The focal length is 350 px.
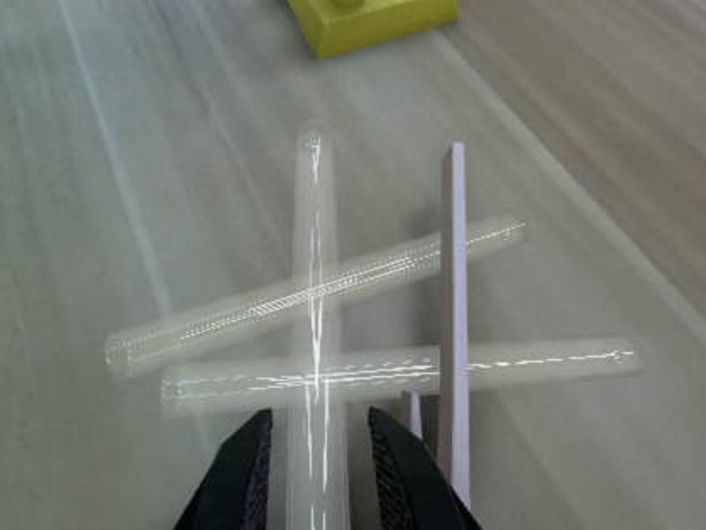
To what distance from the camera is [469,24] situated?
0.626 feet

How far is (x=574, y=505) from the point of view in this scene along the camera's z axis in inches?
4.39

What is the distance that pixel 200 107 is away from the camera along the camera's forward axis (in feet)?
0.492

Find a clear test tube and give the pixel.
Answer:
[314, 502]

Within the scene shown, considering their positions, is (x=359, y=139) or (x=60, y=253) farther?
(x=359, y=139)

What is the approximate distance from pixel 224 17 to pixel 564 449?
0.776ft

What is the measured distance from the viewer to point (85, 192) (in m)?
0.127

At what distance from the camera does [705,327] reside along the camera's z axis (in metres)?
0.139

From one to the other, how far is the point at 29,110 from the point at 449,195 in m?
0.185

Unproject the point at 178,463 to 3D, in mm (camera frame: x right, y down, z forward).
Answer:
(-54, 59, 99)

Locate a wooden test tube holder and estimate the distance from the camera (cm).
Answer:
(452, 337), 9.9 cm

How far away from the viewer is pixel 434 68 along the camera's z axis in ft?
0.576

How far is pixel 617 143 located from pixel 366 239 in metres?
0.122

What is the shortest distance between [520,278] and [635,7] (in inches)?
7.24

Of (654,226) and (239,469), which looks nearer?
(239,469)

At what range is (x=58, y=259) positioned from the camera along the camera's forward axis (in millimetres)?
115

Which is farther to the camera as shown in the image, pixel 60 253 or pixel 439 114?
pixel 439 114

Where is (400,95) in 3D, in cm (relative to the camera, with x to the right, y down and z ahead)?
(1.9, -8.0, 16.6)

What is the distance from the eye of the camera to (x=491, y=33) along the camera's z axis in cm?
19.0
